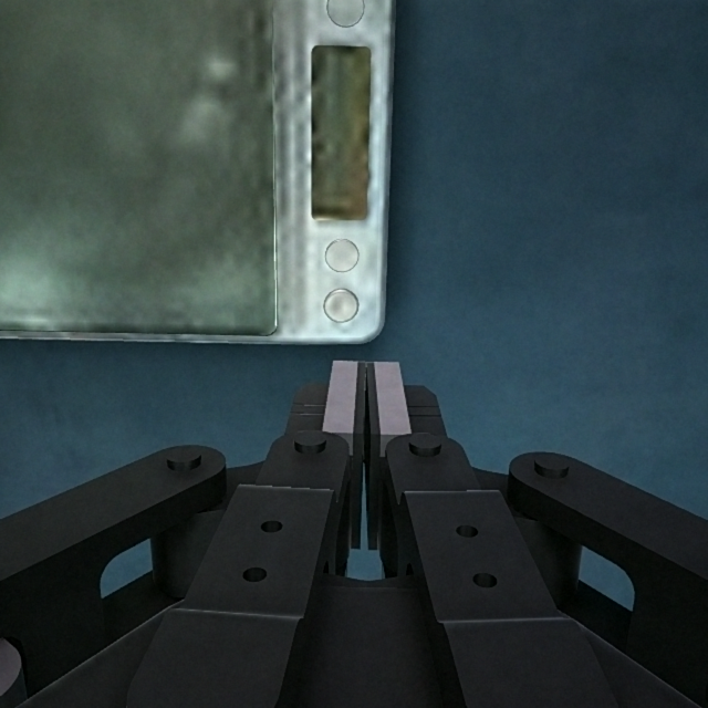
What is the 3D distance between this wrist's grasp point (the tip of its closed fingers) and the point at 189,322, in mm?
62

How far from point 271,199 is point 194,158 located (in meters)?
0.020

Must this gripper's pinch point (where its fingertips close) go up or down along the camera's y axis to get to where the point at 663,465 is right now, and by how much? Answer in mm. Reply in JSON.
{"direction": "down", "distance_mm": 20}

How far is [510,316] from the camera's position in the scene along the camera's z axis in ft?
0.694

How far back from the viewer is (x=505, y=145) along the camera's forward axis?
19.6 centimetres

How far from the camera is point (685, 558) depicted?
91 millimetres

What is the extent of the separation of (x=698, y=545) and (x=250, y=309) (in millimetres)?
126

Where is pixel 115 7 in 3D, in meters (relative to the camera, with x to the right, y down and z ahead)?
(-0.053, -0.077, 0.169)

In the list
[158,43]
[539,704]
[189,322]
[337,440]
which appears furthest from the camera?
[189,322]

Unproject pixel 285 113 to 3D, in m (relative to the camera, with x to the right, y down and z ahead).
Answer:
(-0.016, -0.056, 0.179)

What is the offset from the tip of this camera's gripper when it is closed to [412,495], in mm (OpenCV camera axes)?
(5, 4, -62)

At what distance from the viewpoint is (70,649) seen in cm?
9.5

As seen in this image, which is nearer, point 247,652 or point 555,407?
point 247,652

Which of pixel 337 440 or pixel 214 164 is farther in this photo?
pixel 214 164

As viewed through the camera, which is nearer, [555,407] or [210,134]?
[210,134]

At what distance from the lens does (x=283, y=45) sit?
174mm

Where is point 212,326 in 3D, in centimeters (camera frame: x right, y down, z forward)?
(-3.6, -0.7, 19.4)

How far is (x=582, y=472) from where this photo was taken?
11.0 cm

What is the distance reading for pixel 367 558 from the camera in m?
0.238

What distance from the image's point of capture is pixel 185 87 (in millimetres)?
175

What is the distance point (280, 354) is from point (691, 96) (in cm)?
12.6

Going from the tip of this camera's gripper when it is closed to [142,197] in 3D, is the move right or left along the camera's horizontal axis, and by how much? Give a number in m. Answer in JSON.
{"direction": "left", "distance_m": 0.053}

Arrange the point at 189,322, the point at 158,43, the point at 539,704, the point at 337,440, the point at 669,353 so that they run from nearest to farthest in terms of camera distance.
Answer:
the point at 539,704 < the point at 337,440 < the point at 158,43 < the point at 189,322 < the point at 669,353

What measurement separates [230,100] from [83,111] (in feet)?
0.113

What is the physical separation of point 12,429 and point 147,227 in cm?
8.3

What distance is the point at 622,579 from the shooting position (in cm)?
24.0

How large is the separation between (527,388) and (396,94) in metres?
0.089
